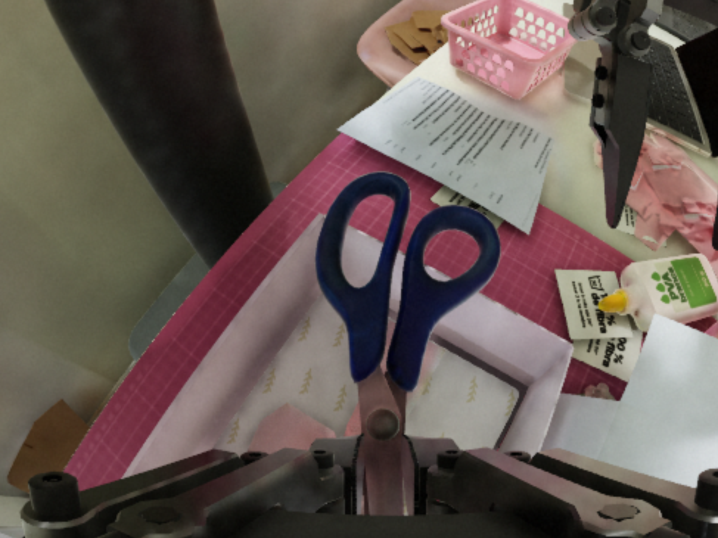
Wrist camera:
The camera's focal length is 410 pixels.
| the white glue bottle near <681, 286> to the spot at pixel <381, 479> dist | 29.3 cm. |
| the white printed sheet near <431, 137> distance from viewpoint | 36.5 cm. |
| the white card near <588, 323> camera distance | 27.3 cm. |
